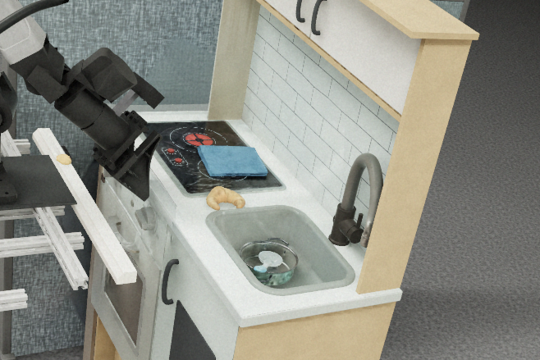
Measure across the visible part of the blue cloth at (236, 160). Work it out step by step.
Physical span ~ 10.9 cm
Endpoints: (202, 160), (261, 160)
Apparent span = 261 - 202 = 59 px
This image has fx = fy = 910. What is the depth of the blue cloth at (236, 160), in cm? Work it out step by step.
Distance from the camera = focal length * physical span / apparent span = 910 * 10.9 / 59 = 168.1 cm
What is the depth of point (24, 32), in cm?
131.3
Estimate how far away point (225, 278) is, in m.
1.377
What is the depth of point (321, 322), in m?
1.414
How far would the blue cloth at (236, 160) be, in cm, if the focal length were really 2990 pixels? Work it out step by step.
Distance from the camera = focal length * physical span / apparent span = 2990 * 10.9 / 59 = 552.4 cm
